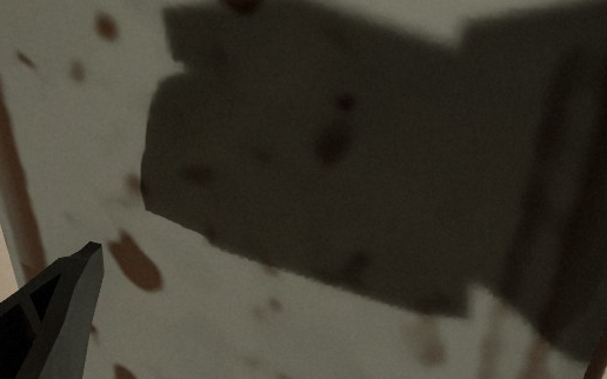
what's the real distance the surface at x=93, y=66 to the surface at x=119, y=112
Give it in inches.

0.3 inches

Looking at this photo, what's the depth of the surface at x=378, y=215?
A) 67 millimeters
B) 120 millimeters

B

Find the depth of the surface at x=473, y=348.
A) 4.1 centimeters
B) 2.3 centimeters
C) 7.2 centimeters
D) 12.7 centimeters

D

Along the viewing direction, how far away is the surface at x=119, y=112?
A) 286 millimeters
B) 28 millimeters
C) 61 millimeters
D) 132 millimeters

D

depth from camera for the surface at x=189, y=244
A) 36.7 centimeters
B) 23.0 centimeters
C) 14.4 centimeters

C

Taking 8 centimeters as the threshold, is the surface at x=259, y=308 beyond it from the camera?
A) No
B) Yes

B

